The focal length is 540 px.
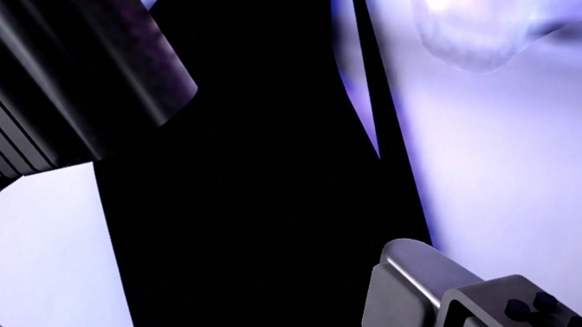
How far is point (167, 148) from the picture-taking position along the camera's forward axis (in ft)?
0.607

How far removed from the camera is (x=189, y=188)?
0.185 metres

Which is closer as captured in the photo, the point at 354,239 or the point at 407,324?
the point at 407,324

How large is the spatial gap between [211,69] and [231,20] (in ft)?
0.056

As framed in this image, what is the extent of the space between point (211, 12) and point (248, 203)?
0.210 feet

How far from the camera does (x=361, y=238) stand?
0.173m

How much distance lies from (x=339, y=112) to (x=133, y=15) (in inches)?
5.04

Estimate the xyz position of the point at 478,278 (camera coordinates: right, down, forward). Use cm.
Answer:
(4.0, 2.4, 11.5)

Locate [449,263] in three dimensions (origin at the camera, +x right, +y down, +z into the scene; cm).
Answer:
(3.5, 2.2, 11.9)

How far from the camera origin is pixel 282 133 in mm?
175

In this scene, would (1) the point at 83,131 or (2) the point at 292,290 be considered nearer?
(1) the point at 83,131

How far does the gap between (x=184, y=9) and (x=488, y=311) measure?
133 mm

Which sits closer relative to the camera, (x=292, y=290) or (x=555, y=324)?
(x=555, y=324)

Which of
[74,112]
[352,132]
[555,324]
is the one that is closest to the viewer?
[74,112]

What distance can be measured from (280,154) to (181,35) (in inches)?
2.03

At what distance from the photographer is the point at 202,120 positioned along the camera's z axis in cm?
18.1

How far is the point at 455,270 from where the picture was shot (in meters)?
0.117

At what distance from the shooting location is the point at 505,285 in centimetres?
10.3

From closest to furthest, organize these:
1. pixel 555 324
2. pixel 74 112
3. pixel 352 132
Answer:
pixel 74 112
pixel 555 324
pixel 352 132

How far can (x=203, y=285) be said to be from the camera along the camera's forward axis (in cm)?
18.8

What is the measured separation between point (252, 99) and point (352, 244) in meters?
0.057

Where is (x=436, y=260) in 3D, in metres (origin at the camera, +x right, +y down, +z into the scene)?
(0.032, 0.022, 0.120)

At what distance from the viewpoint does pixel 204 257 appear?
0.612ft
